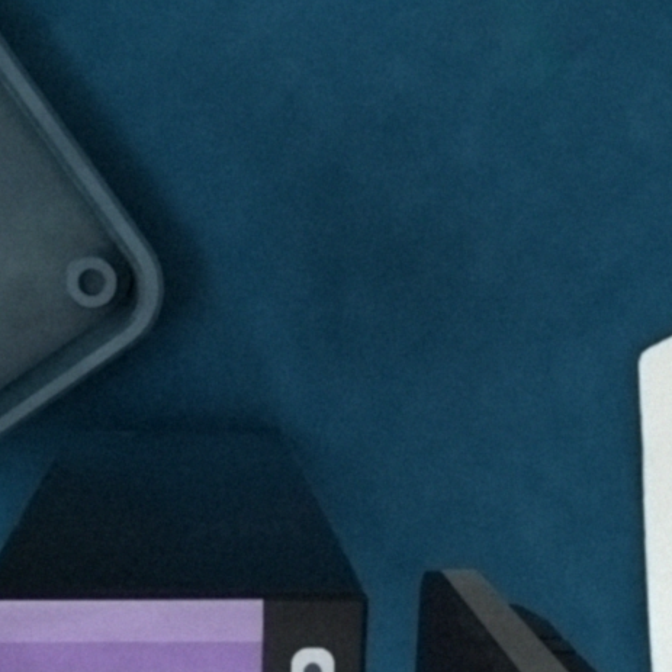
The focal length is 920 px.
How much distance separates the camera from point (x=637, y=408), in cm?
Approximately 21.8 cm.
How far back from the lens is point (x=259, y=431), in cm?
Approximately 19.8 cm.
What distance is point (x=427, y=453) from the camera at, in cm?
Approximately 21.2 cm.
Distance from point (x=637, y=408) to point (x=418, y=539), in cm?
Approximately 5.6 cm.
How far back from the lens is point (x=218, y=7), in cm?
Approximately 19.4 cm.
